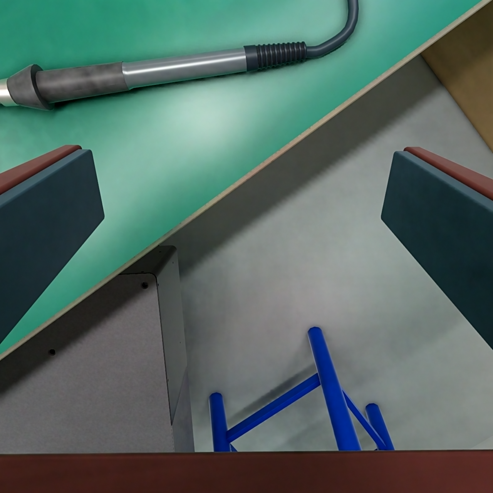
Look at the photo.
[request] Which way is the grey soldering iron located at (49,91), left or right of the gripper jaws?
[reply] left
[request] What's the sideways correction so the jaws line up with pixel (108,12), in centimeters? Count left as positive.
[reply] 6.7
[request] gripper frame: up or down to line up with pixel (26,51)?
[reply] up
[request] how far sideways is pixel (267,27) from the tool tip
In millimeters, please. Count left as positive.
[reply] -13
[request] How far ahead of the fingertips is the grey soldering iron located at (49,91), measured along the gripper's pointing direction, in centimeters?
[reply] 8.2
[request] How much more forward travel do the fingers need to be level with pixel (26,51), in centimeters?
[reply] 10.2
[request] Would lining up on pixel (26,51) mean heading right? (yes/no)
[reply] No
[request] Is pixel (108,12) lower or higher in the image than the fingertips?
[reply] Higher
